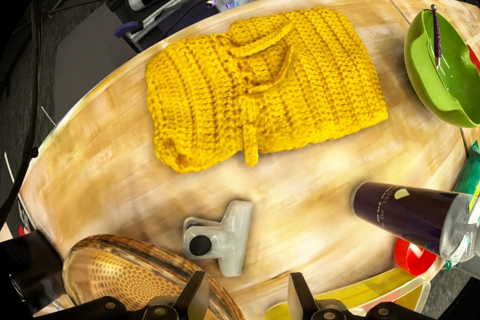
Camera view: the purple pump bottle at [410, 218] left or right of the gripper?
right

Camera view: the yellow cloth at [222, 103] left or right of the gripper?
left

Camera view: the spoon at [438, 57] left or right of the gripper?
right

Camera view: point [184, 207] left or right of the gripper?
left

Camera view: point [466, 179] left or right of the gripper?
right

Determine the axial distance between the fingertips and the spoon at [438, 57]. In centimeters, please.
4.6 centimeters

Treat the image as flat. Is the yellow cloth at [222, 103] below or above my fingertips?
above

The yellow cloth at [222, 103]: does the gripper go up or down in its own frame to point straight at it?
up

